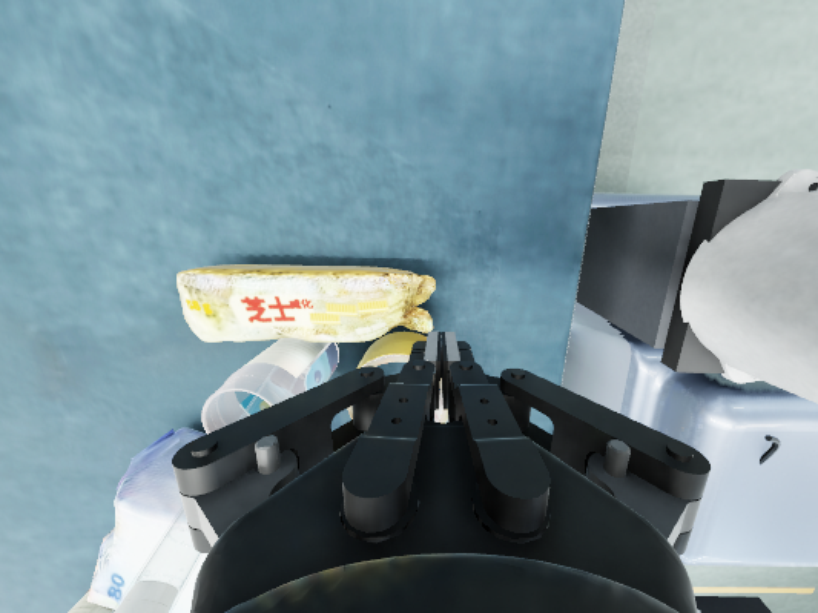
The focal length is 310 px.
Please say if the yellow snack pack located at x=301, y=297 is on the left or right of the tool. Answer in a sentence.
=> That's left.
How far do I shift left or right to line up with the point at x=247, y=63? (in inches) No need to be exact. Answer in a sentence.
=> My estimate is 6 inches left.
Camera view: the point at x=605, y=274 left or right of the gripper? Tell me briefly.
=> Right, judging by the image.
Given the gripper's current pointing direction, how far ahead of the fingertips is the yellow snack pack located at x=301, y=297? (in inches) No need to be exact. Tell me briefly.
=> Roughly 3 inches ahead of the tips.
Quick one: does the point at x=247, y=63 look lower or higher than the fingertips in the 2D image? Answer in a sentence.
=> The point at x=247, y=63 is higher in the 2D image.
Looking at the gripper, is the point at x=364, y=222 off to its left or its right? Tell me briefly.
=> Should be left.
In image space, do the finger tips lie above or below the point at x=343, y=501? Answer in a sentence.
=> The finger tips appear above the point at x=343, y=501 in the photo.
